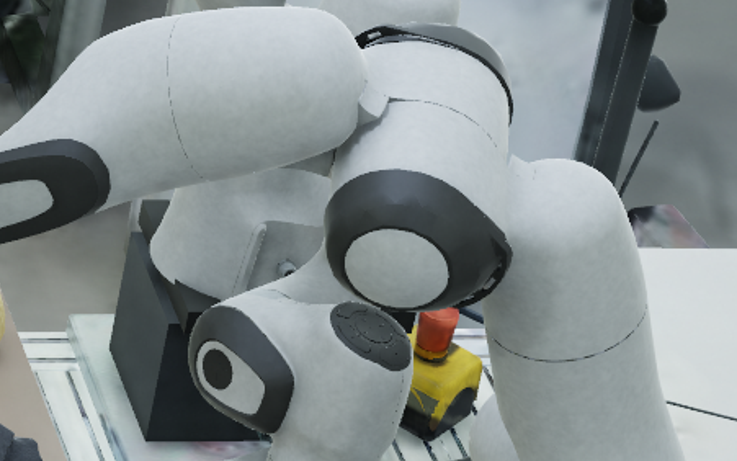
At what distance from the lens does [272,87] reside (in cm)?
305.2

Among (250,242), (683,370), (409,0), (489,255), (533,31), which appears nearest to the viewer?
(489,255)

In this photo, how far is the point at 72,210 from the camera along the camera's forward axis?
3.081 meters

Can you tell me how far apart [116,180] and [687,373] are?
4.252 feet

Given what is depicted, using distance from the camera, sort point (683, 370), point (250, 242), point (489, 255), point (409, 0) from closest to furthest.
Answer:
point (489, 255)
point (409, 0)
point (250, 242)
point (683, 370)

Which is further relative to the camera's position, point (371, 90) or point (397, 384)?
point (397, 384)

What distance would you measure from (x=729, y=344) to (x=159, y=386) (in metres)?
0.566

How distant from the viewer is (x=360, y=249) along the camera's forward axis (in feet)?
9.988

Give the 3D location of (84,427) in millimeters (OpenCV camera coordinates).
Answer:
(-246, 170, 4163)

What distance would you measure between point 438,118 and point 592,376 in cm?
21.2

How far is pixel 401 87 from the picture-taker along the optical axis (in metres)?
3.103

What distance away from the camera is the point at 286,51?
3.054 metres

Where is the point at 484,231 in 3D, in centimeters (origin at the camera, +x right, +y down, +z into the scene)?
(7.4, 0.1, 306.0)

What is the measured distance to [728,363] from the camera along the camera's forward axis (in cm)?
431.8

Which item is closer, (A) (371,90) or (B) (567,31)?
(A) (371,90)

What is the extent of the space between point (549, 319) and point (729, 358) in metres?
1.216

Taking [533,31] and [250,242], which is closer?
[250,242]

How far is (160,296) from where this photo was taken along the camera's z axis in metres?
4.089

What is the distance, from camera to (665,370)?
4290 millimetres

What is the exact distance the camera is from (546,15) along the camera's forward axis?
5614 mm

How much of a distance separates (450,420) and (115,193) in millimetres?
1201

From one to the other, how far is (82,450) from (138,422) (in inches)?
2.10

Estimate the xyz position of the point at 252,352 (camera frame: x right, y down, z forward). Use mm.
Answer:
(-89, 93, 3691)
